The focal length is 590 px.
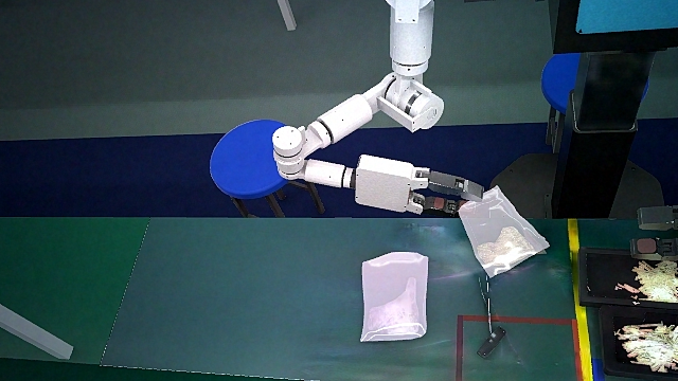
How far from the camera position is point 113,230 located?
1554 mm

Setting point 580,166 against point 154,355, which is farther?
point 580,166

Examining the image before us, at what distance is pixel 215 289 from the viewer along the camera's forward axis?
4.559 ft

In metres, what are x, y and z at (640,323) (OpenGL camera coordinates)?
(0.586, -0.259, -1.142)

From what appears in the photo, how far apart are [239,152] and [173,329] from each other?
2.593ft

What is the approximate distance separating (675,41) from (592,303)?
529 mm

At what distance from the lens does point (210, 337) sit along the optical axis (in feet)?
4.343

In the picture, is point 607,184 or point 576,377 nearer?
point 576,377

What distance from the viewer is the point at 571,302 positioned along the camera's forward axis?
1200 mm

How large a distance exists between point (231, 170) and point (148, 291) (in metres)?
0.632

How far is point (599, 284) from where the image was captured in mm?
1199

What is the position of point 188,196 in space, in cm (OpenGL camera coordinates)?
(-65.5, -2.5, -254.8)

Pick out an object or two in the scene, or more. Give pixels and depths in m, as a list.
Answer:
- black tray (603, 272): 1.210 m
- blue stool (241, 169): 1.959 m
- translucent bag (395, 279): 1.285 m

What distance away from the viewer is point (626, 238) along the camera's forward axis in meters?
1.251

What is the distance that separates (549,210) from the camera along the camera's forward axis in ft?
6.106

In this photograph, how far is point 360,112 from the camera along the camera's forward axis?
1.401 m

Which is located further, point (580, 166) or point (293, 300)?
point (580, 166)

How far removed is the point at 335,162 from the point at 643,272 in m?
1.470
